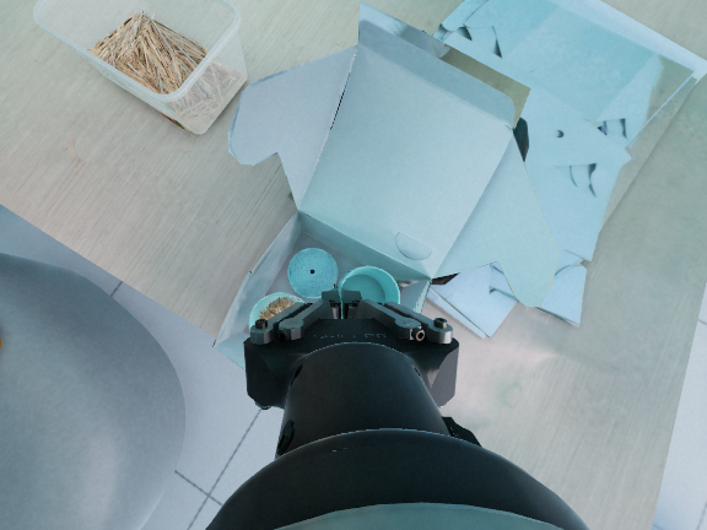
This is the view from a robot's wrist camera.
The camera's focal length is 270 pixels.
**How far does the blue holder lid at pixel (316,274) lie from the point of view of this shot? (Unit: cm)**
26.4

**How far back from the lens is the spot at pixel (54,520)? (Unit: cm)**
24.9

**What's the depth to the spot at pixel (416,228)? (Unit: cm)**
21.9

